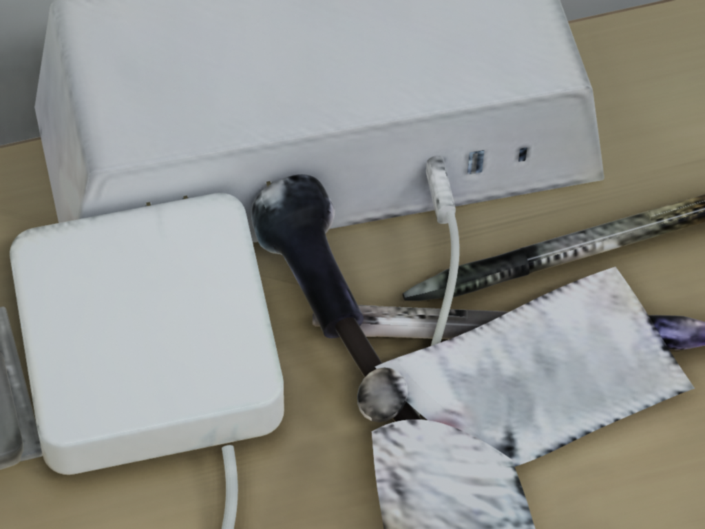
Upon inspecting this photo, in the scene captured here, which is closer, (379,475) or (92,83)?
(379,475)

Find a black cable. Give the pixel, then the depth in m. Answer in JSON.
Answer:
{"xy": [356, 344], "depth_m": 0.822}

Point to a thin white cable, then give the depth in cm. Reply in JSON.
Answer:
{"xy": [440, 181], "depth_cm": 85.3}

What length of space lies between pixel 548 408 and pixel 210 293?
115mm

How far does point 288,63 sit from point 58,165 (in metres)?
0.088

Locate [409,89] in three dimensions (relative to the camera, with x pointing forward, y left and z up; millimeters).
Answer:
(844, -19, 58)

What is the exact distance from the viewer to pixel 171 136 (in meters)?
0.830

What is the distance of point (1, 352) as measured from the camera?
84.3cm

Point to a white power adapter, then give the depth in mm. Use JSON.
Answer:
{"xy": [119, 353], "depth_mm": 811}

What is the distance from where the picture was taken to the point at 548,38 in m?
0.857

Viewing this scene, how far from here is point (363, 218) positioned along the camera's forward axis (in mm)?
878

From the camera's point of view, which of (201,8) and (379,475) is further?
(201,8)

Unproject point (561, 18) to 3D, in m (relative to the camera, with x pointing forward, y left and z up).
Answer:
(0.863, -0.071, 0.084)

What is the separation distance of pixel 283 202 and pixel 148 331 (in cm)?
6.5

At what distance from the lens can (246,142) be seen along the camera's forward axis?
82.9 centimetres

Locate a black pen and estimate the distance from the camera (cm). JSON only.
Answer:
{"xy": [491, 273], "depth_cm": 85.9}

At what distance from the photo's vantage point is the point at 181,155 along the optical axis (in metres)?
0.826

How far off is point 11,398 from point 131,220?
0.070 metres

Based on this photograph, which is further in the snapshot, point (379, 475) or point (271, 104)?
point (271, 104)

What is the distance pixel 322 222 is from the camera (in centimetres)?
84.3

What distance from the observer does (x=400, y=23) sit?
2.821 ft
